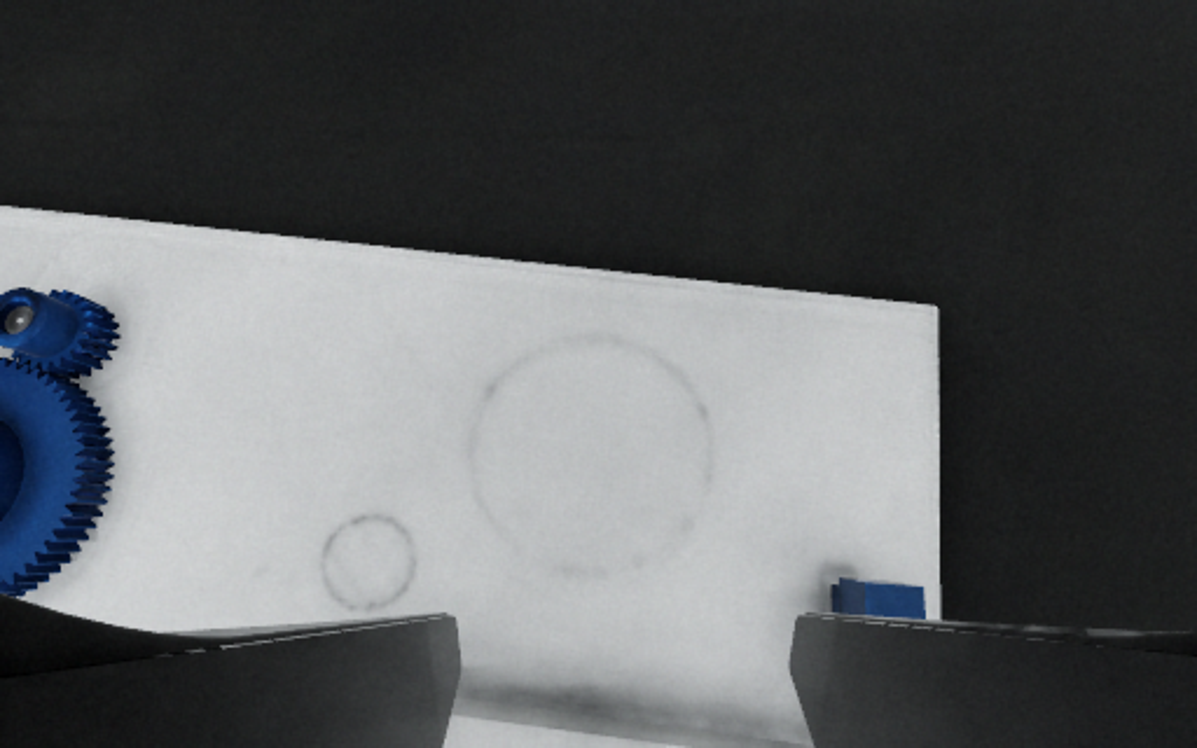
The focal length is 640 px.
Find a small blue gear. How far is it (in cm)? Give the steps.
Pixel: (64, 319)
Edges: (57, 373), (62, 292)
Size in pixels = √((62 − 57)² + (373 − 292)²) = 81 px
True size ≈ 2.1 cm
Distance from the camera = focal length × true size / size in pixels = 640 × 2.1 / 81 = 16.6 cm
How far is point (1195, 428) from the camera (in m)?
0.170
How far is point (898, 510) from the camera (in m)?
0.160
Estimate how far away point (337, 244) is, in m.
0.179
